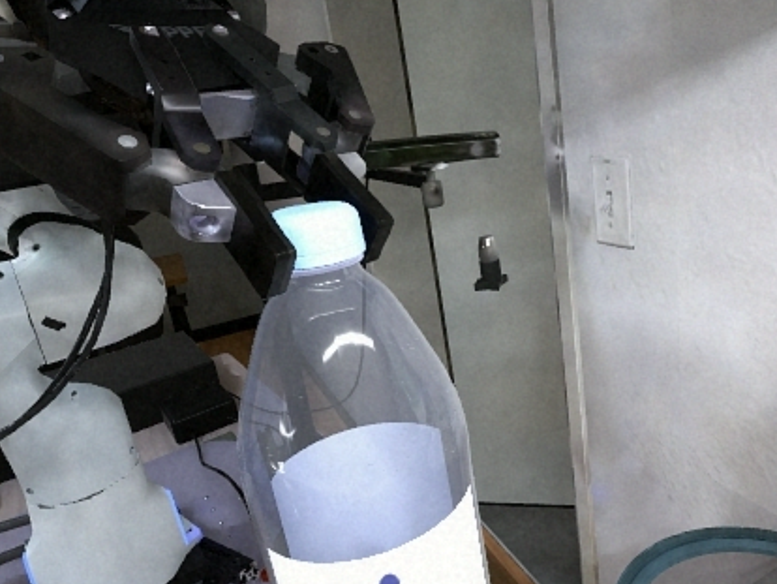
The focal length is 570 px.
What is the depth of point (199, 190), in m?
0.171
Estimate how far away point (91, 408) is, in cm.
59.9
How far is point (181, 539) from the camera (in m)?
0.695
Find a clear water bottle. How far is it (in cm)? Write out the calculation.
Position in the image: (348, 579)
Opposite edges: (251, 521), (474, 486)
Apparent span = √((474 − 251)² + (521 − 486)²) = 226 px
Actual span ≈ 7.4 cm
Depth = focal length × actual span ÷ apparent span = 570 × 7.4 ÷ 226 = 18.7 cm
